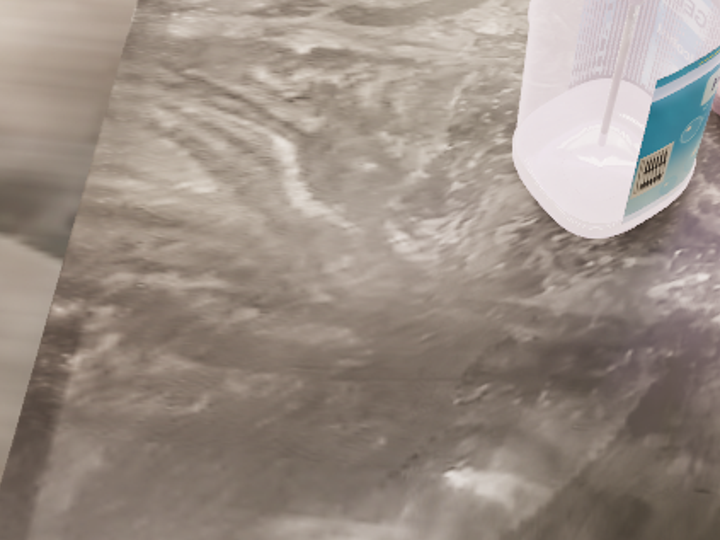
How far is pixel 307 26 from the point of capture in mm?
1101

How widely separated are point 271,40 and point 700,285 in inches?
14.21

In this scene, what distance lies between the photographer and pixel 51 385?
3.145 feet

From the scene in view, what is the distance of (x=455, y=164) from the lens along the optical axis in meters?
1.037

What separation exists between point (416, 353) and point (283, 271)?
0.107 metres

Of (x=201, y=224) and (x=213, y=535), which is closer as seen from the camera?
(x=213, y=535)

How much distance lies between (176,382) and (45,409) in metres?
0.083

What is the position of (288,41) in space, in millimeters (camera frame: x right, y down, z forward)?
(-53, -168, 1094)

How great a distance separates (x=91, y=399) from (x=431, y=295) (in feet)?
0.751

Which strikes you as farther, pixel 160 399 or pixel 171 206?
pixel 171 206

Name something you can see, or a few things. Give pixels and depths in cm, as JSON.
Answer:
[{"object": "hand sanitizer bottle", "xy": [640, 48], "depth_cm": 83.3}]

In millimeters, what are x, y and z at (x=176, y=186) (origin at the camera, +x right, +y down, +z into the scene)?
(-127, -58, 1032)

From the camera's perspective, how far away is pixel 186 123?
41.70 inches

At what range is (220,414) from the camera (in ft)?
3.102

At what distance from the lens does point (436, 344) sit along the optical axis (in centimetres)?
96.7

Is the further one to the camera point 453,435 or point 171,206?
point 171,206

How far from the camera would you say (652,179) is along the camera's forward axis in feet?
3.116

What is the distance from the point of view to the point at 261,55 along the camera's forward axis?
108.8 cm
